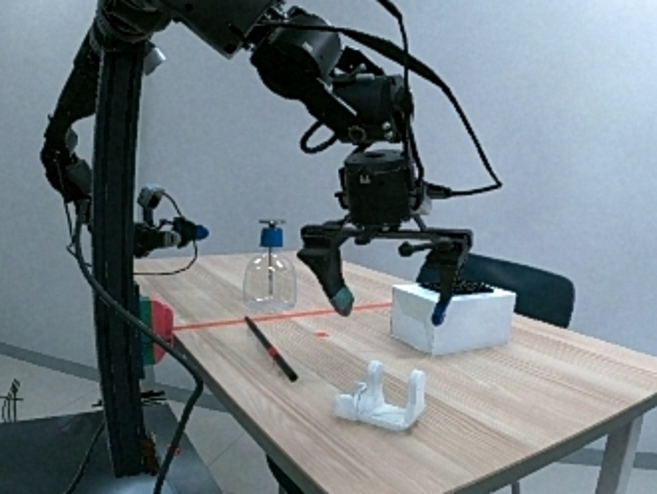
Query: which is deeper the spot at (518, 90) or the spot at (285, 128)
Format: JSON
Result: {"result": "spot at (285, 128)"}
Query: how far away is the white box at (458, 327) from the camera in this shot
I need it in mm. Format: JSON
Result: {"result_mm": 738}
Query: What depth does the camera see the clear flask at (271, 281) at in mm? Format: JSON
Result: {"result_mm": 906}
Query: closer one? the spot at (385, 293) / the spot at (393, 427)
Format: JSON
Result: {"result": "spot at (393, 427)"}
Query: the camera and the spot at (120, 321) less than 510 millimeters apart? Format: JSON
Result: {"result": false}
Query: Check: the spot at (225, 66) nearer than 3000 millimeters to camera? Format: JSON
Result: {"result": true}
